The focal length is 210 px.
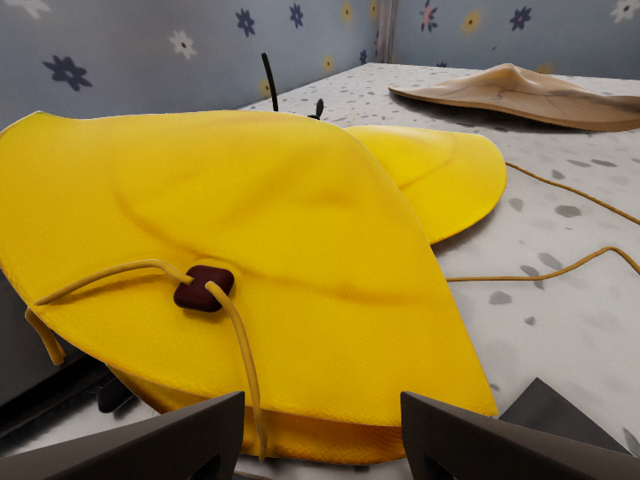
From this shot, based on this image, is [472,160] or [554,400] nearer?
[554,400]

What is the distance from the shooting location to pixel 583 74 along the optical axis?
0.457 metres

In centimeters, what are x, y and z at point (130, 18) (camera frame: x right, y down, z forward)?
(-27.2, -31.8, 30.5)

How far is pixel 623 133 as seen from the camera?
0.259 meters

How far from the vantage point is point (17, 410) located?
11.1 centimetres

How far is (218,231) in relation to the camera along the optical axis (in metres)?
0.099

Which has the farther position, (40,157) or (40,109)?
(40,109)

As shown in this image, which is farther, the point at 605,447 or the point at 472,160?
the point at 472,160

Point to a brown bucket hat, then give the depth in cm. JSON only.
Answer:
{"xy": [515, 96], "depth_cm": 31.0}

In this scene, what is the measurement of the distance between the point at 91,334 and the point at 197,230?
0.053m

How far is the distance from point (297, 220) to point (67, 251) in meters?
0.104

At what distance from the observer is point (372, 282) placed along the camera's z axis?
96mm

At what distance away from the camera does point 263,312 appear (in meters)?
0.085

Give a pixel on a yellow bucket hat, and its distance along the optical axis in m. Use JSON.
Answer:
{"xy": [474, 175], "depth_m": 0.185}

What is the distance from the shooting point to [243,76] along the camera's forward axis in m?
0.437

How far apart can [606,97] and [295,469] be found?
1.847 feet

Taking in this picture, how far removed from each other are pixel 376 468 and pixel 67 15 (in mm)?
546

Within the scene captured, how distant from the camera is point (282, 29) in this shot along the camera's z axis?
0.451m

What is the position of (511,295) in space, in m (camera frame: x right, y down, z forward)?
(0.128, 0.037, 0.138)
